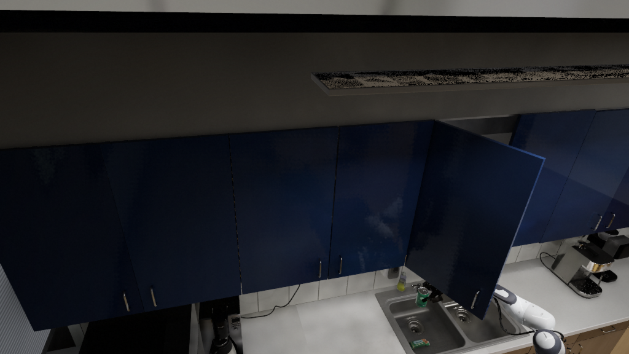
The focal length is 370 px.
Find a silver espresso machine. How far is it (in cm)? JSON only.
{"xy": [572, 263], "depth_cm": 265.1}
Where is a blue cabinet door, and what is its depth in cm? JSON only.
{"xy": [468, 170], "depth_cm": 154.0}
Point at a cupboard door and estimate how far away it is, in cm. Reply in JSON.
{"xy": [152, 205], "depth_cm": 143.2}
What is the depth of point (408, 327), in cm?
250.4
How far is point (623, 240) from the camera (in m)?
2.66
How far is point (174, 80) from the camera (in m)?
1.25
